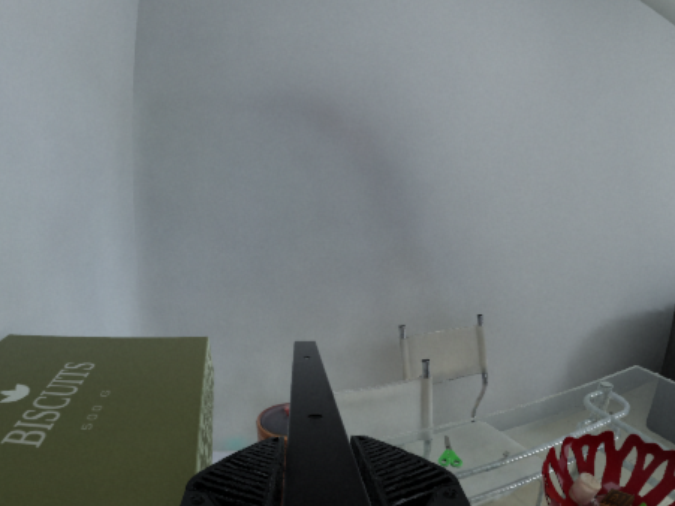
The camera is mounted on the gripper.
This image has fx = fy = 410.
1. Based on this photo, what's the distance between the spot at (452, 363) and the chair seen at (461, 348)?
2.6 inches
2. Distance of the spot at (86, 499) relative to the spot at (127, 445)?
1.9 inches
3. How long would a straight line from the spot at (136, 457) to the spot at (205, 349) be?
6.4 inches
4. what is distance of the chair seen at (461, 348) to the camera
56.8 inches
